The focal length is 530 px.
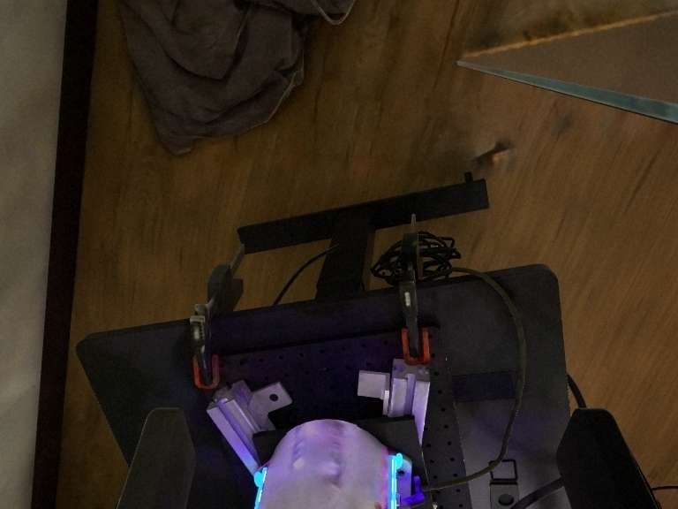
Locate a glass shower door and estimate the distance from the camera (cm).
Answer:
(583, 63), 54.8 cm

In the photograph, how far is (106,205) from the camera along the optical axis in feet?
4.62

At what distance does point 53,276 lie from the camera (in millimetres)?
1380

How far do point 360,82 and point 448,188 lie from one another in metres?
0.32

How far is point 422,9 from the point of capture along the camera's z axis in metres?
1.17

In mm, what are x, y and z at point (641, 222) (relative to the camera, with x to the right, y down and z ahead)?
(734, -78, 1290)

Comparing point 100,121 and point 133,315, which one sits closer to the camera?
point 100,121

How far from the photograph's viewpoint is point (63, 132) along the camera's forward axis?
4.061ft

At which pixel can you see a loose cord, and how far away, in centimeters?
(522, 375), 58.2 centimeters

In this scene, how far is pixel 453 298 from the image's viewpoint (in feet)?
1.96

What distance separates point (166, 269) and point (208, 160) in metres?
0.34

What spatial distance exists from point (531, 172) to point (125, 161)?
39.76 inches

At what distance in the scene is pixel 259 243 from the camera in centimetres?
132.7

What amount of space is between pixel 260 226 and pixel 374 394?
0.76 m

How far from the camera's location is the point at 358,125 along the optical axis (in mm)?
1271

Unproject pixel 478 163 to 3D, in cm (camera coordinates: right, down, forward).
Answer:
(33.4, -21.9, 127.6)

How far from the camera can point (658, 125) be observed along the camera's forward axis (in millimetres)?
1208

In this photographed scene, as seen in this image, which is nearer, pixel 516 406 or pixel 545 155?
pixel 516 406

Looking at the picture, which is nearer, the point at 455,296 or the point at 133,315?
the point at 455,296
